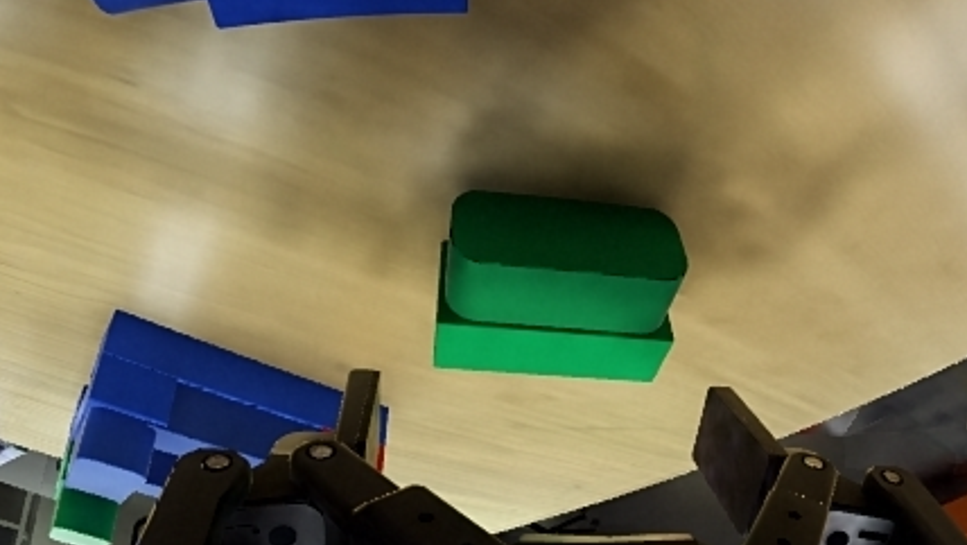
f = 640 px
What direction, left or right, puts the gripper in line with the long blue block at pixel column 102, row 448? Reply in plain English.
left
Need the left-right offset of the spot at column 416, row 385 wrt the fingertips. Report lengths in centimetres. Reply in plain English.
From here, 3.8 cm left.
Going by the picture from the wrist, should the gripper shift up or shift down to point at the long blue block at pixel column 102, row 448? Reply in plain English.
Shift down.
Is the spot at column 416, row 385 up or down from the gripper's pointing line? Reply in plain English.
It's down in the gripper's frame.
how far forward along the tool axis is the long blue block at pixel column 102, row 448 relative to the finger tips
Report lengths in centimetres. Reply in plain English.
About 1.9 cm, forward only.
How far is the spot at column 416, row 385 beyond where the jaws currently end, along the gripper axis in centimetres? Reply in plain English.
About 8.7 cm along the axis.
